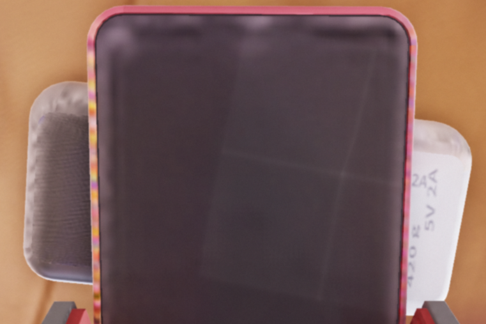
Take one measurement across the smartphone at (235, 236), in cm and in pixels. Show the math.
True size ~ 7.7 cm
Edges: (91, 236), (409, 236)
Size in pixels = 409 - 91 = 318 px
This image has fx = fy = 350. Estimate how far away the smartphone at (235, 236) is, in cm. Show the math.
Distance = focal length * true size / size in pixels = 350 * 7.7 / 318 = 8.5 cm
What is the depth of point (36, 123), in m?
0.11
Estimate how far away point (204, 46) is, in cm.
8.2
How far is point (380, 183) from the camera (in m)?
0.08
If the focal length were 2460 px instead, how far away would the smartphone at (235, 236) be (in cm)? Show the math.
Distance = focal length * true size / size in pixels = 2460 * 7.7 / 318 = 59.6 cm
